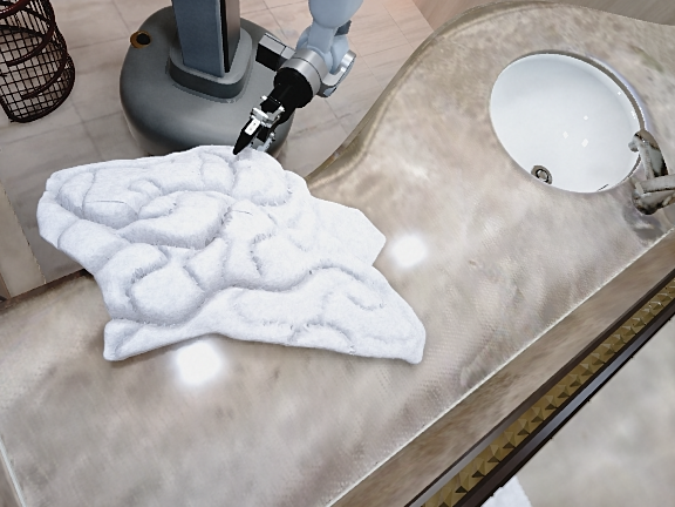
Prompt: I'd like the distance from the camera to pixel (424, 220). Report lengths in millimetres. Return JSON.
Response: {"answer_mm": 687}

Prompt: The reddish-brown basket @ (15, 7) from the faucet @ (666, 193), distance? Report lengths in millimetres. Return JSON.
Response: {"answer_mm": 1532}

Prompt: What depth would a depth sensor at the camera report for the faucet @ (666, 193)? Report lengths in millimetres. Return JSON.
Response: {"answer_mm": 827}

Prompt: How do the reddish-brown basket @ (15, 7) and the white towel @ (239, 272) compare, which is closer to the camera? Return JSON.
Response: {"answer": "white towel"}

